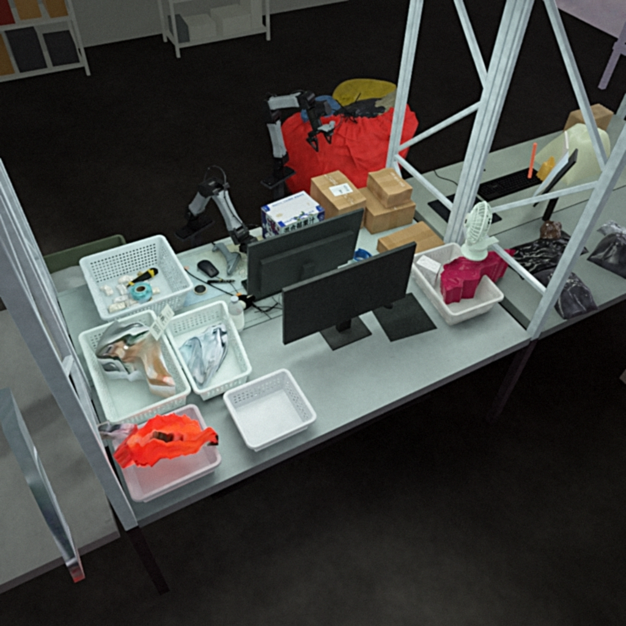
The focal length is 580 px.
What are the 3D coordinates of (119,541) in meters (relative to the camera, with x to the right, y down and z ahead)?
(-0.880, 1.041, 2.641)

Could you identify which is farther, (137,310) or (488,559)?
(488,559)

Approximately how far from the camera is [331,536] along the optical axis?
269.0 cm

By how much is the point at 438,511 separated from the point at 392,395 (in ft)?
2.684

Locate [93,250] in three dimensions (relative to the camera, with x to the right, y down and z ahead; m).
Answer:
(-1.205, -0.341, 3.193)

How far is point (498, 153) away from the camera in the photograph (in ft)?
11.604

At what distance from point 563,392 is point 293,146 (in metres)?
2.244

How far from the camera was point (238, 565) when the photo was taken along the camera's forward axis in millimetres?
2589

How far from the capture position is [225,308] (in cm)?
248.9

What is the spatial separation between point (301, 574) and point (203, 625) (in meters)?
0.459

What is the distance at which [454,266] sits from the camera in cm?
269.8

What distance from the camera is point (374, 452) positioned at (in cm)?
298.4

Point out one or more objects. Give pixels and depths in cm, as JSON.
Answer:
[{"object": "brown parcel box", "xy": [392, 197], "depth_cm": 288.4}, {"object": "black computer monitor", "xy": [288, 261], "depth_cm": 246.2}, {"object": "white plastic basket", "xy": [130, 388], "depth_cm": 231.2}, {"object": "red-orange plastic bag", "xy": [181, 434], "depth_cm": 196.7}]

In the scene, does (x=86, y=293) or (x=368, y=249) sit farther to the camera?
(x=368, y=249)

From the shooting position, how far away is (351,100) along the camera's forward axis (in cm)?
386.4

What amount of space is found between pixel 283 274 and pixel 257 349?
1.136 ft

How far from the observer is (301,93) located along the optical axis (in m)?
2.872

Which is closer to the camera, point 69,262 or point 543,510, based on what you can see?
point 543,510
